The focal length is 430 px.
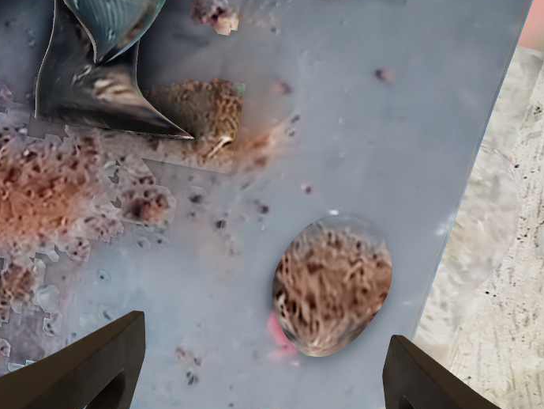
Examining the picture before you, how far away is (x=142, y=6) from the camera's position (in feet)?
0.595

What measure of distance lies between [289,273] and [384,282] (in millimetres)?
49

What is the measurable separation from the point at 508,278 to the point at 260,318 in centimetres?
88.3

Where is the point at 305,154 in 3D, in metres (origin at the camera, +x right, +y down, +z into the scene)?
(0.017, -0.025, 0.215)

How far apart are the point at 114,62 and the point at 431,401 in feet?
0.575

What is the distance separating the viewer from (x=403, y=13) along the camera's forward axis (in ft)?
0.682

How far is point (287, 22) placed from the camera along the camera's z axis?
0.686 feet

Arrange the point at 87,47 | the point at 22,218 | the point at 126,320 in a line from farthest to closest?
the point at 22,218 → the point at 87,47 → the point at 126,320

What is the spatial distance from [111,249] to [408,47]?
0.586 ft

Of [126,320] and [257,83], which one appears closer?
[126,320]

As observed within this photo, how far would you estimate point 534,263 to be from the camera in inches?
36.27

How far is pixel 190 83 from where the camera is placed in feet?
0.696

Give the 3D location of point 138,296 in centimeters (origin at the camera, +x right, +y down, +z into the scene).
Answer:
(-6.8, 4.7, 22.3)

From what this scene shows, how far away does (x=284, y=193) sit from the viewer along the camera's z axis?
217 millimetres

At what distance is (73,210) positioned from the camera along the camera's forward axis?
0.217 metres

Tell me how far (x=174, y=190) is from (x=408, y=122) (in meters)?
0.122

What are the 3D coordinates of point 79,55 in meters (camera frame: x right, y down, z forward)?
(-0.087, -0.067, 0.196)

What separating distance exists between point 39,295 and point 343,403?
16.6 centimetres

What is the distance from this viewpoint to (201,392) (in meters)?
0.227

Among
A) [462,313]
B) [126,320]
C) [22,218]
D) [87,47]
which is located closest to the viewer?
[126,320]

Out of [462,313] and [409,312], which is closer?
[409,312]

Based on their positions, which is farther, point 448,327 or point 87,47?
point 448,327

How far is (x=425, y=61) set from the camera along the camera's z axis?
0.688 ft
